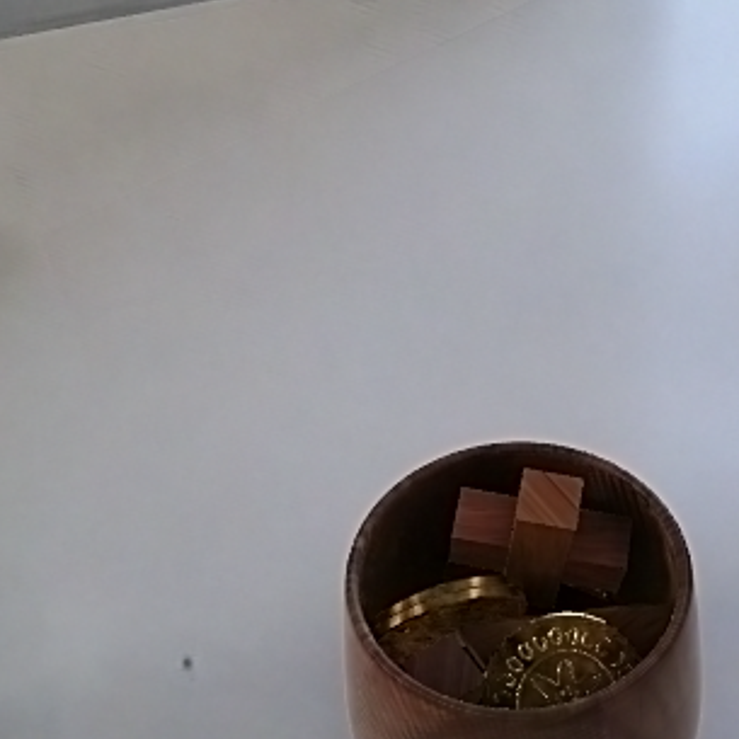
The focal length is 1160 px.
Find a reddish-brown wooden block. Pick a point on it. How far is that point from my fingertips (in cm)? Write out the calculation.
Where the fingertips would meet: at (419, 693), depth ≈ 12.6 cm
Reddish-brown wooden block: at (480, 517), depth ≈ 23.6 cm
Forward = object depth - fingertip depth = 23.6 - 12.6 = 11.0 cm
Right of the fingertips ≈ 1.0 cm
Down from the fingertips ≈ -1.3 cm
Distance = sqrt(forward^2 + right^2 + down^2) = sqrt(11.0^2 + 1.0^2 + (-1.3)^2) = 11.1 cm
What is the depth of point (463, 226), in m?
0.428
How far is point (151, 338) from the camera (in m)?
0.398
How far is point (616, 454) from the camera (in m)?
0.345
